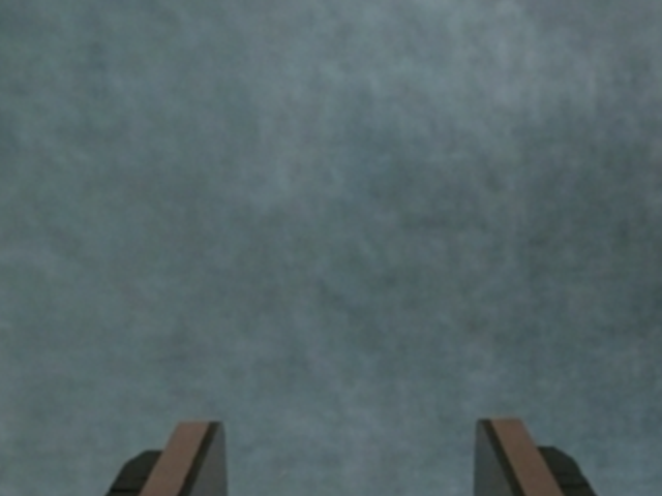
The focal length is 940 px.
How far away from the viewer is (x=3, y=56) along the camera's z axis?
0.408m

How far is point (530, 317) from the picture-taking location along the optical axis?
1.372 feet

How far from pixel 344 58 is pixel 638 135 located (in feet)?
0.424

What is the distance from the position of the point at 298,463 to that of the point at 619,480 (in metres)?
0.152

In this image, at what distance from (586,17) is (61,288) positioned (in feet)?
0.835

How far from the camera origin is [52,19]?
1.326 feet

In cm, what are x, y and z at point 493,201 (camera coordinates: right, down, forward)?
(7.1, -2.0, 41.0)

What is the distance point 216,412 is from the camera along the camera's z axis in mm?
433

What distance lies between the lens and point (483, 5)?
1.297 ft

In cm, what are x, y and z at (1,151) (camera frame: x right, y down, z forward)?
(-14.0, -4.0, 41.5)

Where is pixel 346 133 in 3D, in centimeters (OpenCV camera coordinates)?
(0.7, -4.8, 40.7)

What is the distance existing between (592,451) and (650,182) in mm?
127

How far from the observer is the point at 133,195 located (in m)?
0.416

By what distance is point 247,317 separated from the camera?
1.390 ft

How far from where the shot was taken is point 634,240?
410mm

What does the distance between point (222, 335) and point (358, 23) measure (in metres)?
0.148

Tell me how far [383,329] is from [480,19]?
0.456 feet

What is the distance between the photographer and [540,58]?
39.8 cm
